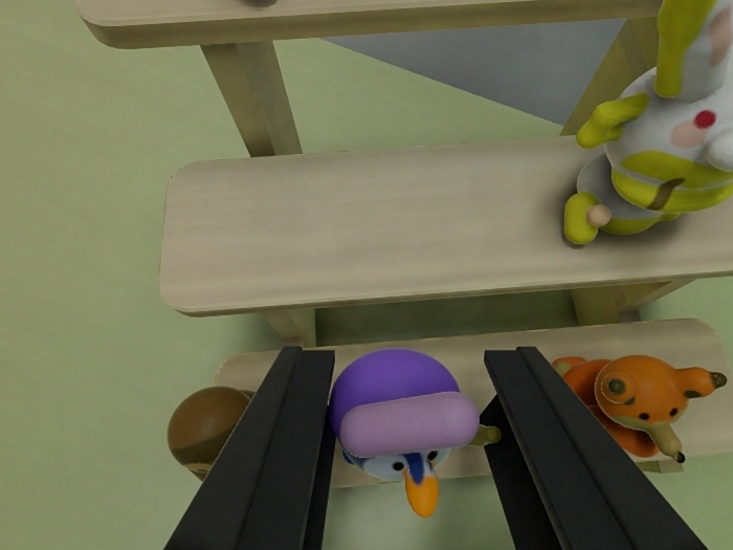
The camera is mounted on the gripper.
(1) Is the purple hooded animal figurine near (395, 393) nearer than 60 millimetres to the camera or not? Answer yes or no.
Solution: no
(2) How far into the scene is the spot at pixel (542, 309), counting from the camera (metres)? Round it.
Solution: 0.23 metres or so.
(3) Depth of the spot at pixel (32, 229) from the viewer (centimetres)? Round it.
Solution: Approximately 25 centimetres.
